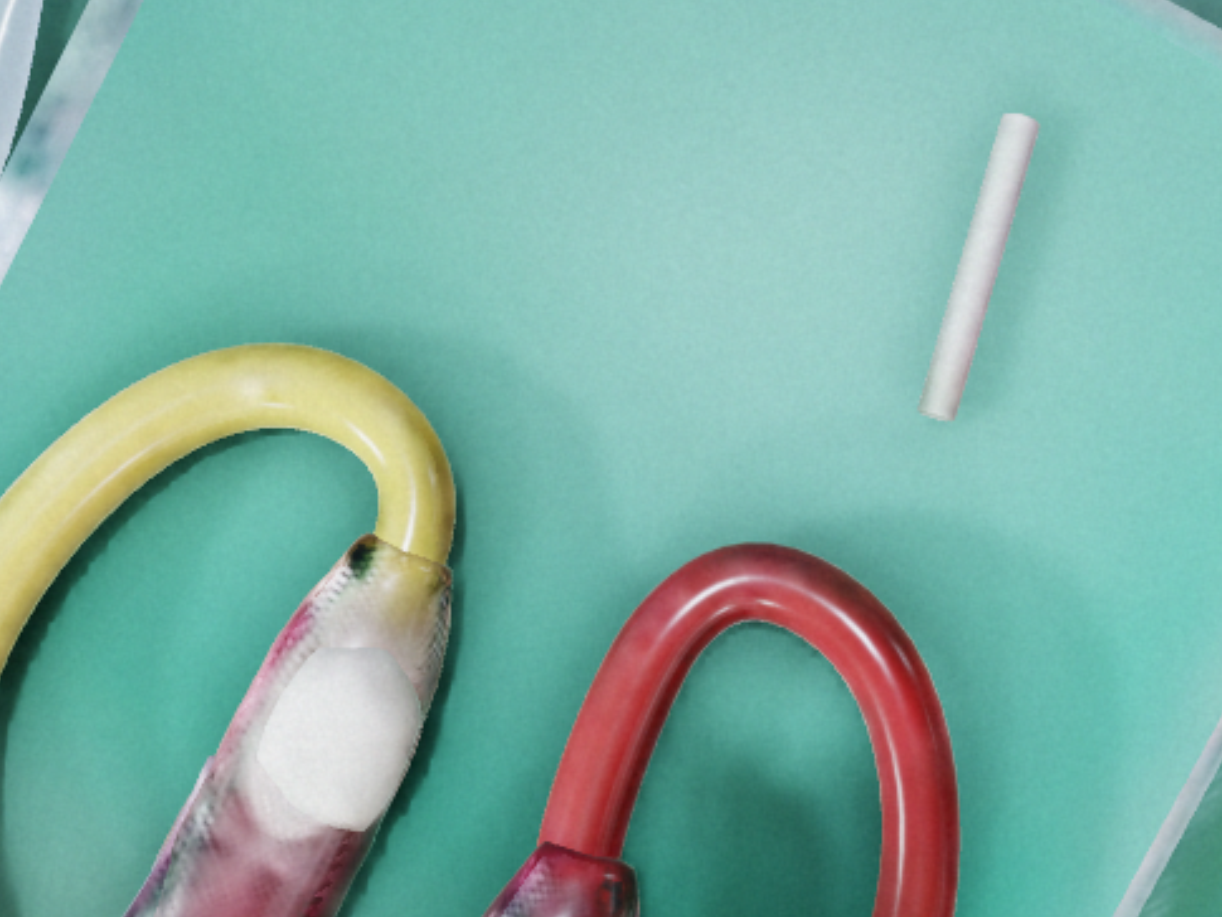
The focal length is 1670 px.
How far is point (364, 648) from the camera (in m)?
0.188
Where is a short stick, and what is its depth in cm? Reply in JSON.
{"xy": [1016, 127], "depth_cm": 19.9}
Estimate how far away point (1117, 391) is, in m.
0.203
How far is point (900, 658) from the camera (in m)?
0.190
